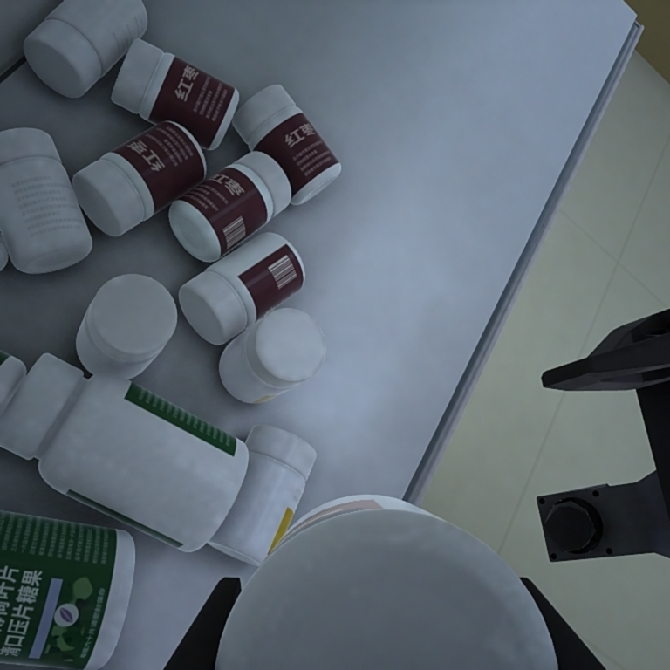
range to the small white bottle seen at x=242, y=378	0.303 meters.
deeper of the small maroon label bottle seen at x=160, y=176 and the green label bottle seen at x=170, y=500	The small maroon label bottle.
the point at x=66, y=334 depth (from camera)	0.304 meters.
